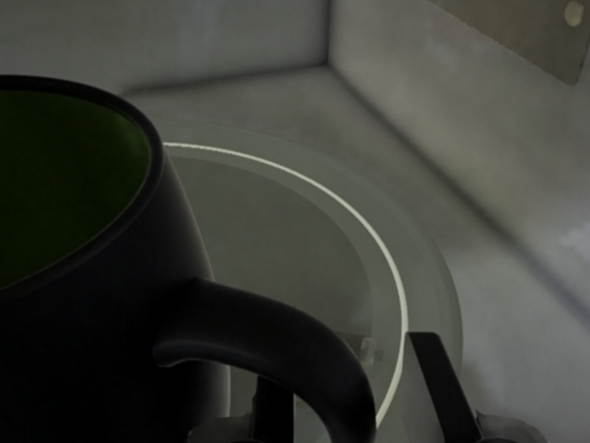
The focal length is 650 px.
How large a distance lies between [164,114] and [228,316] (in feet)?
0.942

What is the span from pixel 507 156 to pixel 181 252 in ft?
0.634

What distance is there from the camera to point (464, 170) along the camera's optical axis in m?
0.308

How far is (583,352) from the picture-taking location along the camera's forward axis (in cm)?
23.0

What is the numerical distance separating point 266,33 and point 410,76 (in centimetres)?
11.5

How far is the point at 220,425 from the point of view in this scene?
0.372ft

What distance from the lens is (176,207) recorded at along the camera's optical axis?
122 millimetres

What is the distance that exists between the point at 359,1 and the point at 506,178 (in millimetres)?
156

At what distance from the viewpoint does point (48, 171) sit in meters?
0.172

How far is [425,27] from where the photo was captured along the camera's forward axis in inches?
12.52

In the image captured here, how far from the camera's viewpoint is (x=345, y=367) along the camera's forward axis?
115mm

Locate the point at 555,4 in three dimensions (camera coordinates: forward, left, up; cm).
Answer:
(23.3, -9.1, 7.6)

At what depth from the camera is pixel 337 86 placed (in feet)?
1.361

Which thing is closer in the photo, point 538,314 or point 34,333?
point 34,333

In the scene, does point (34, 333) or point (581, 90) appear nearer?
point (34, 333)

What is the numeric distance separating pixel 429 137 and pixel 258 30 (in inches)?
5.57

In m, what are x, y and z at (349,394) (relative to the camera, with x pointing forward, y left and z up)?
(0.114, -0.010, -0.031)

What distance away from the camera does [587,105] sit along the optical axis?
8.98 inches

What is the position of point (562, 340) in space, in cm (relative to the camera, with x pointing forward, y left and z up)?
(23.4, -9.7, -4.3)
